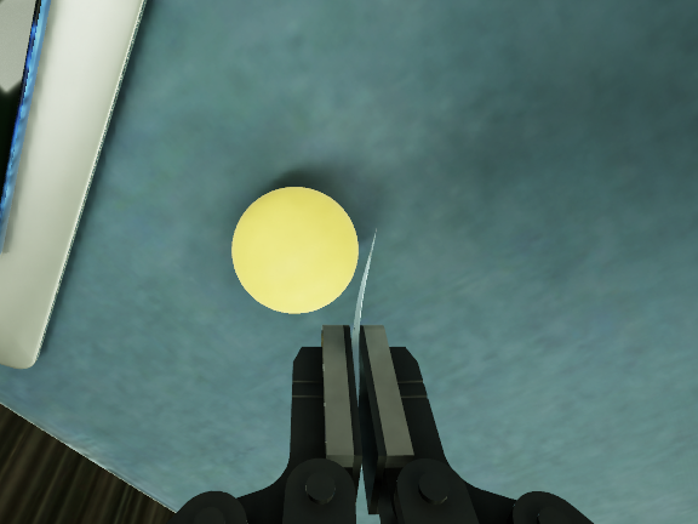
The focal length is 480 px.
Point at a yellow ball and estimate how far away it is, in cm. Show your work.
Location: (293, 237)
Edges: (250, 206), (339, 294)
Size in the image = √((339 - 250)² + (294 - 206)²) = 125 px
Physical size ≈ 4.7 cm
Depth = focal length × physical size / size in the image = 480 × 4.7 / 125 = 18.0 cm
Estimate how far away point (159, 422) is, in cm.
30.3
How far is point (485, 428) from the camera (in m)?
0.301
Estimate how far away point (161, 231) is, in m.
0.220
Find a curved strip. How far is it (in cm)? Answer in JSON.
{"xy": [353, 342], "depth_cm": 12.2}
